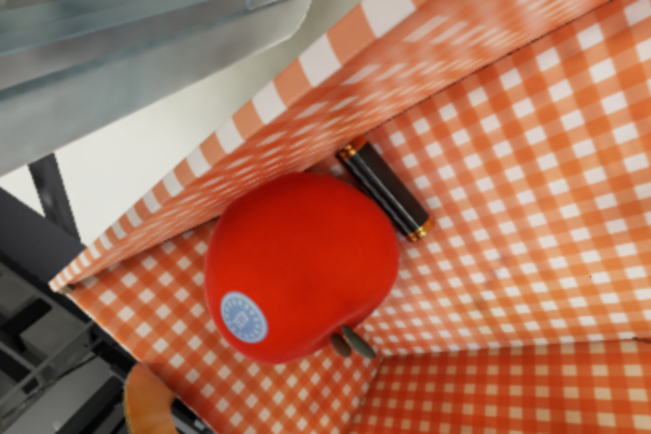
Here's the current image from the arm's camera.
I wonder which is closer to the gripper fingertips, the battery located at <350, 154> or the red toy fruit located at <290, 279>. red toy fruit
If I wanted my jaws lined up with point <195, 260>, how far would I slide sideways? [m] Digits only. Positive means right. -0.049
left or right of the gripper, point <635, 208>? right
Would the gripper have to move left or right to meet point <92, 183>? left
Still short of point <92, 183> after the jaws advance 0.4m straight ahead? no
